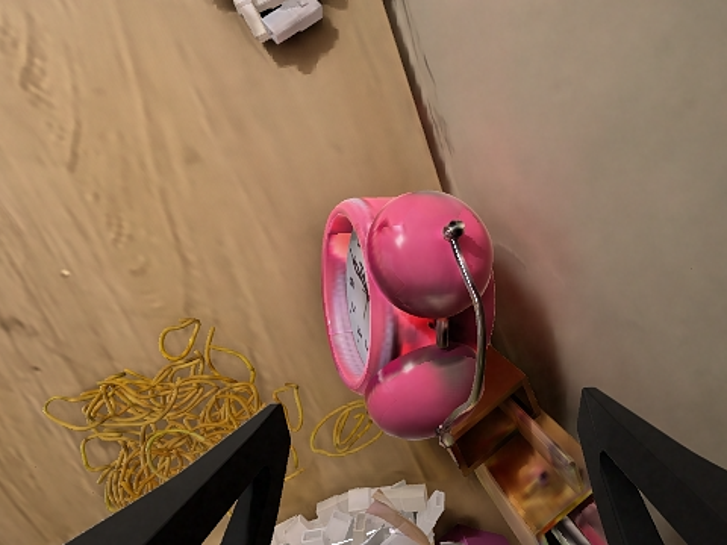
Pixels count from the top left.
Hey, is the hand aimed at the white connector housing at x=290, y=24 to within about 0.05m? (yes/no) no
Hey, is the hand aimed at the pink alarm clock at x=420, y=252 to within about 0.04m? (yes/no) yes
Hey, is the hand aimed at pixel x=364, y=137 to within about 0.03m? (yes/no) no
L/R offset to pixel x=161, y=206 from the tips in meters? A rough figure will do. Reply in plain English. Just about 0.13m left.
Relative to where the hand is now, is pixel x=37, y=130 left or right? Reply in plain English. Pixel x=37, y=130? left.
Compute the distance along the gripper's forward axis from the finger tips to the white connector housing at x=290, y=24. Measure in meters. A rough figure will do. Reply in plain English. The white connector housing at x=290, y=24: 0.15m.
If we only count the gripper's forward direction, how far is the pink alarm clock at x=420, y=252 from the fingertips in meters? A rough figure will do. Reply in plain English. Around 0.05m forward.
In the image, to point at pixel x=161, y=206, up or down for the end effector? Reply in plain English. Up, in the camera frame.
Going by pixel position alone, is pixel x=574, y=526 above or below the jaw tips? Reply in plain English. Pixel x=574, y=526 appears below the jaw tips in the picture.
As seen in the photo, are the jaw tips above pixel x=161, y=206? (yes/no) No.
